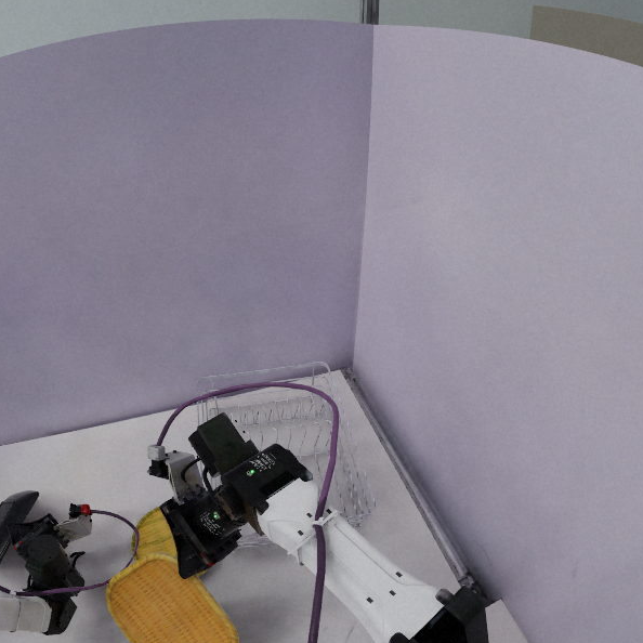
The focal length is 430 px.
viewer distance to the black square plate near 21,504 = 64.4 centimetres
farther one between the spot at 48,393 and the spot at 185,457 = the spot at 48,393
the spot at 147,325-the spot at 329,618 closer to camera = the spot at 329,618
